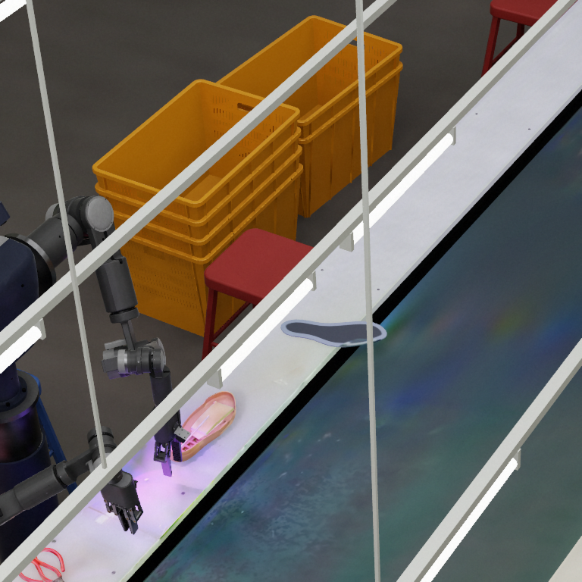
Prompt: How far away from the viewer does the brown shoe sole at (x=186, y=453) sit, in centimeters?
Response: About 441cm

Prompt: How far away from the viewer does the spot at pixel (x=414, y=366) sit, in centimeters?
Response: About 473cm

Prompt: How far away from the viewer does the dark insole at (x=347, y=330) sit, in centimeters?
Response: About 477cm

